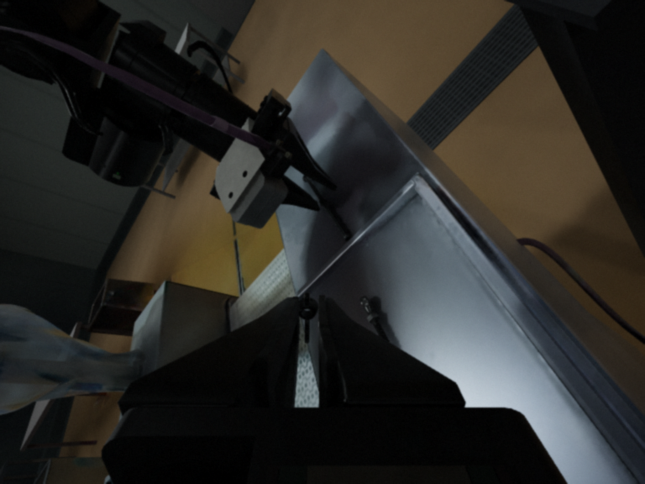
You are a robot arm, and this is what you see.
Prompt: Range to the spot at pixel (369, 188)?
Response: 301 mm.

Prompt: How far back from the lens is the spot at pixel (353, 243)?
Response: 281 mm.

Prompt: So how far away from us is the spot at pixel (593, 97) in this picture?
Response: 329 mm.

Prompt: Taking 160 mm as the threshold, is the spot at pixel (75, 104) beyond it from the camera?
Response: Yes.

Prompt: Which is the more faraway one, the spot at pixel (544, 25) or the spot at pixel (490, 255)?
Response: The spot at pixel (544, 25).

Prompt: Say whether the spot at pixel (574, 88) is located less than 500 mm from the camera that shot this.
Response: Yes.

